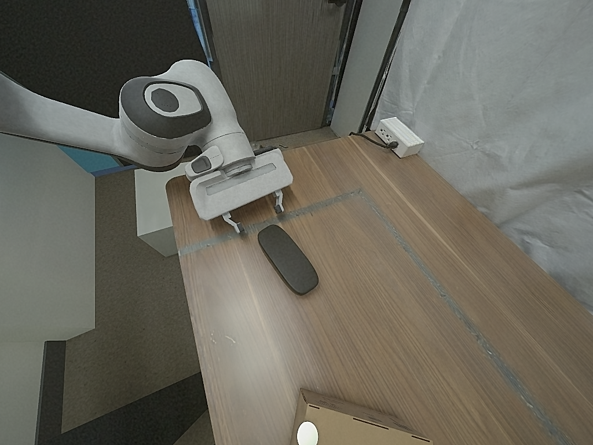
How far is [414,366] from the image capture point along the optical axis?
333 millimetres

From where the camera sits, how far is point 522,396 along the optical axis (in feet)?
1.066

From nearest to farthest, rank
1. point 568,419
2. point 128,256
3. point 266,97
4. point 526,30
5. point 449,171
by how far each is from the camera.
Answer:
point 568,419 < point 526,30 < point 449,171 < point 128,256 < point 266,97

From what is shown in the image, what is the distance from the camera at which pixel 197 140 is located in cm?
33.7

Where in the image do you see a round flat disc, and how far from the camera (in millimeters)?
[307, 436], 216 millimeters

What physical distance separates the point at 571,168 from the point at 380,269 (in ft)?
1.300

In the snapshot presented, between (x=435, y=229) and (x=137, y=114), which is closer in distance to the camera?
(x=137, y=114)

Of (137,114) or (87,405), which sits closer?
(137,114)

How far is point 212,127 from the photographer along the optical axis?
0.325 metres

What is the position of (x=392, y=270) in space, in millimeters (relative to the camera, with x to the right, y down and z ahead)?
(207, 103, 419)

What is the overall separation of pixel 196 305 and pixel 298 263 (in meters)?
0.199

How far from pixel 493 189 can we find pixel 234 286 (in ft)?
2.120

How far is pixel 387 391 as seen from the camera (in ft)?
1.026

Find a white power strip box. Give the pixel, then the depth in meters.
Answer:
[390,135], 0.614 meters

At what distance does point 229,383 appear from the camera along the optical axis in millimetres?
301

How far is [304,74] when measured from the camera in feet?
5.272

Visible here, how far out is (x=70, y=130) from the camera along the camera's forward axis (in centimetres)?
28.8

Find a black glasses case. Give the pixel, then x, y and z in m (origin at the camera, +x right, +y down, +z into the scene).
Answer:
(282,260), at (-0.026, 0.073, 0.372)

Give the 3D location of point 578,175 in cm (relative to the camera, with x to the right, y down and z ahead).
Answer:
(53.7, -8.9, 36.9)

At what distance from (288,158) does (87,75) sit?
1359 mm
